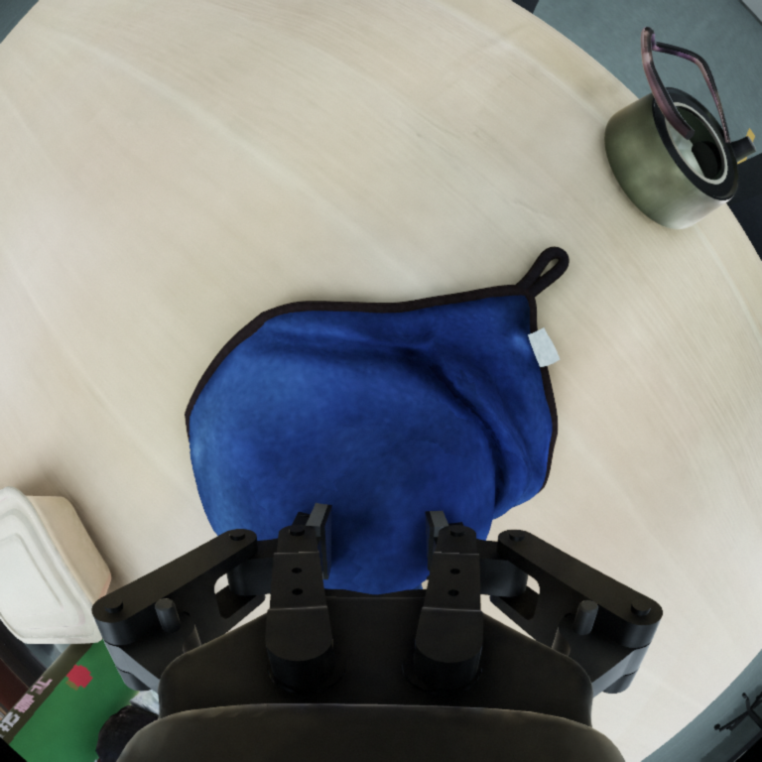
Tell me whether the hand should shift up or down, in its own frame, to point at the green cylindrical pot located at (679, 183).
Move up.

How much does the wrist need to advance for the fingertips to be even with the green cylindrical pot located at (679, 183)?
Estimated 14 mm.

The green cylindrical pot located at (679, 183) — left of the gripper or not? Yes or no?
No

